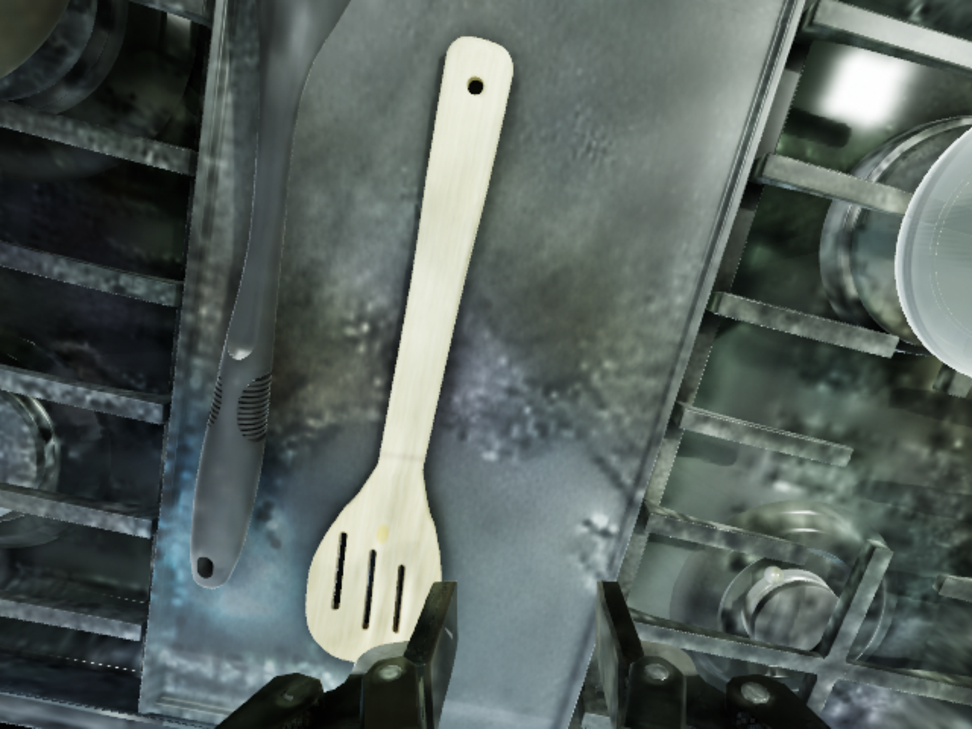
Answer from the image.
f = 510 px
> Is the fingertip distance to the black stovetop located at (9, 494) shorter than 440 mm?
Yes.
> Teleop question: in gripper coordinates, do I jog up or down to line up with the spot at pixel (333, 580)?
Down.
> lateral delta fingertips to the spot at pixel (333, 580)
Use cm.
Left by 9.7 cm.
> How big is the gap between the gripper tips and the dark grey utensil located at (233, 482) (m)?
Approximately 0.149 m.
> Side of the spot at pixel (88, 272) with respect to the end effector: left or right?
Left.
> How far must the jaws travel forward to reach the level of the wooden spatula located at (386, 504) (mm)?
Approximately 88 mm.
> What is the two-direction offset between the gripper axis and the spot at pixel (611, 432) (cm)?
Right by 4.1 cm; up by 3.4 cm.
